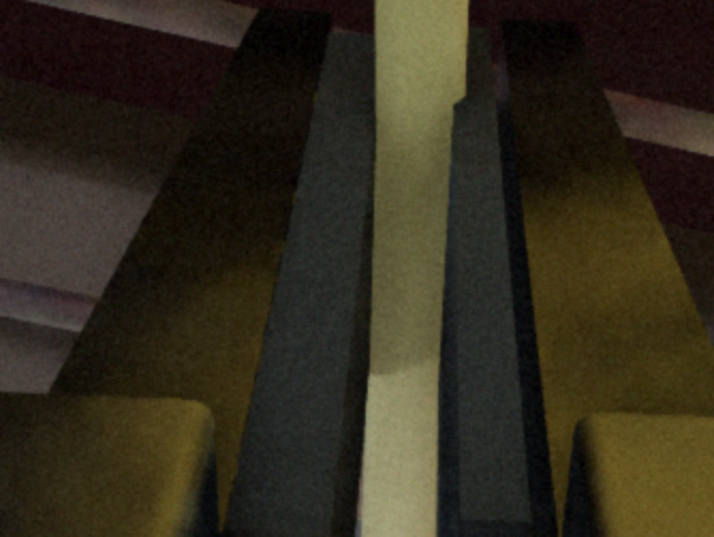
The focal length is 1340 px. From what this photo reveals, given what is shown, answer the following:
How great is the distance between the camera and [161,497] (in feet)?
0.103

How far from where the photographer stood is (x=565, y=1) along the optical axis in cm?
20.9

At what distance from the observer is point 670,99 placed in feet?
0.536

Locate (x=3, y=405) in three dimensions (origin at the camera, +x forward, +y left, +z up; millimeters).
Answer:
(35, 9, -3)

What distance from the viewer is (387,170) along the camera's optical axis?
64 mm

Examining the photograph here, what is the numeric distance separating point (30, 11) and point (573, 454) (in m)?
0.114

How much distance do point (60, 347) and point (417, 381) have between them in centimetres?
5.0

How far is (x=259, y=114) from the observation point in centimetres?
6.2

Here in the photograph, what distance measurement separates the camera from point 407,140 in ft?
0.208

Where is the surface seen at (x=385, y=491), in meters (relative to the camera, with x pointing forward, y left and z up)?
(0.073, -0.002, -0.012)

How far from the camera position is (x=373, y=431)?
0.071 meters

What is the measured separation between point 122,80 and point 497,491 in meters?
0.092

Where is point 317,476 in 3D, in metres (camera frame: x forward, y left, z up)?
(0.040, 0.001, -0.006)

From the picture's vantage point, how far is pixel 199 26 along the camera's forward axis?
85 millimetres

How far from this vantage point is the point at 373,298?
6.8 centimetres

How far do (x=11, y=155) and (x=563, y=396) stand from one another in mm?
71

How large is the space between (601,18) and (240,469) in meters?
0.173
